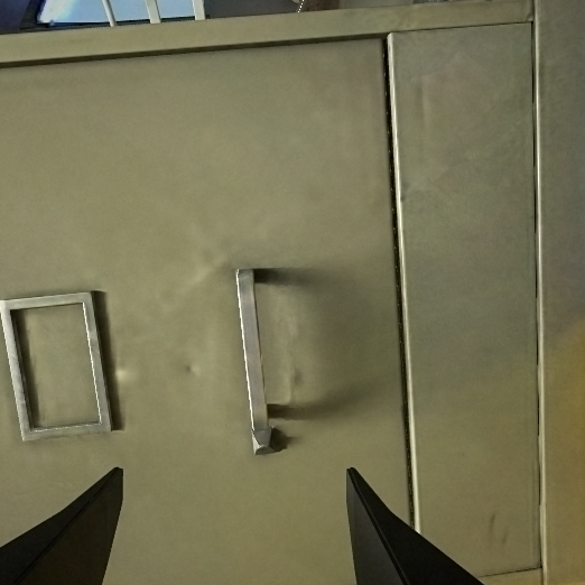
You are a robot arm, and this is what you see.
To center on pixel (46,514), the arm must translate left.
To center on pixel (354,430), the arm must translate right.
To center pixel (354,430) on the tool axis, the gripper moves 7cm right and 3cm down.
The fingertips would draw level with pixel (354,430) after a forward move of 14cm.
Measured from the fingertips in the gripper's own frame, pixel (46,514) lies 13cm left, 8cm down and 13cm forward.
